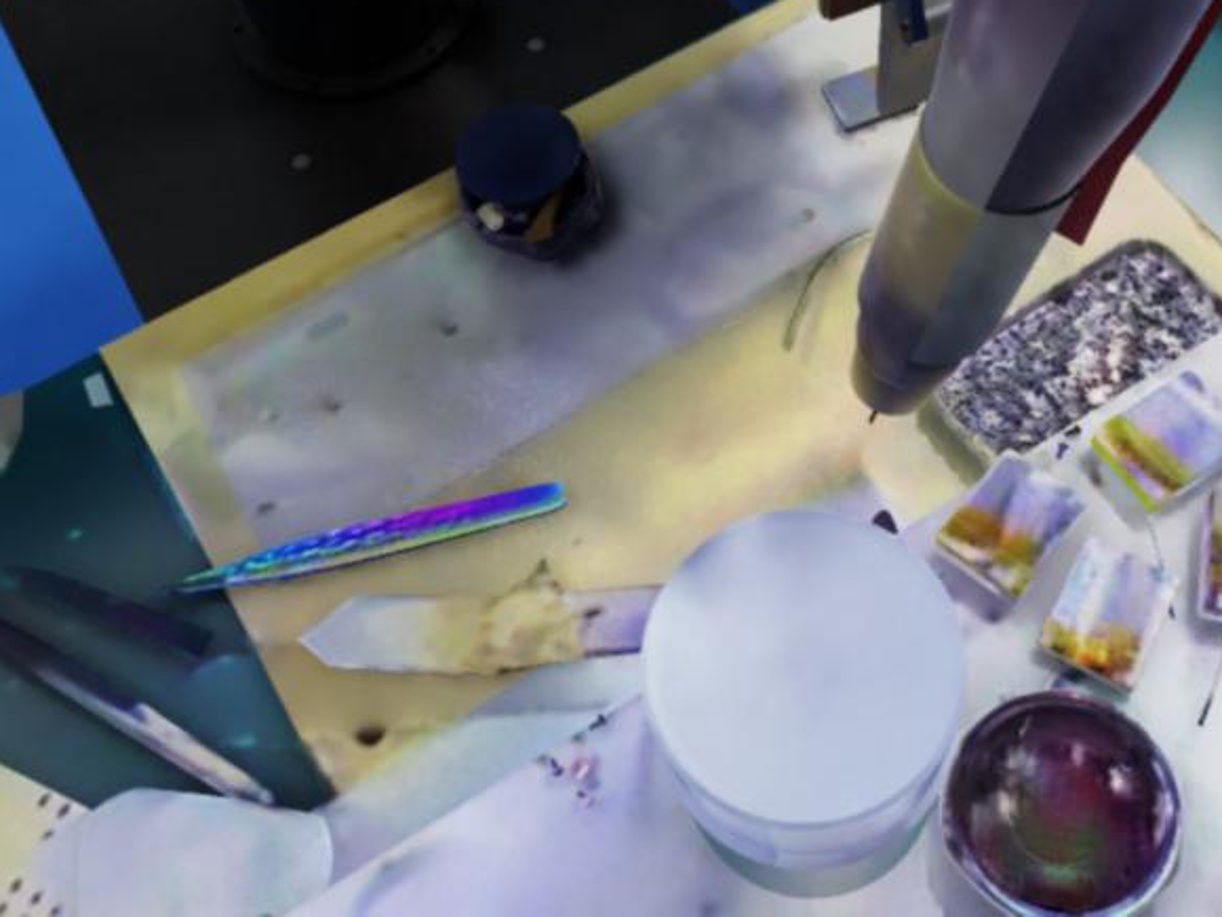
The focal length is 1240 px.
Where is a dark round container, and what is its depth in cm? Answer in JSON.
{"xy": [1035, 802], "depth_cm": 25.6}
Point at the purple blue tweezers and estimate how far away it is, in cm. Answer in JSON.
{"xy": [449, 517], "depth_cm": 37.4}
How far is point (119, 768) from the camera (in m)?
0.352
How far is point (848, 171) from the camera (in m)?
0.430
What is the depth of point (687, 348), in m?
0.401
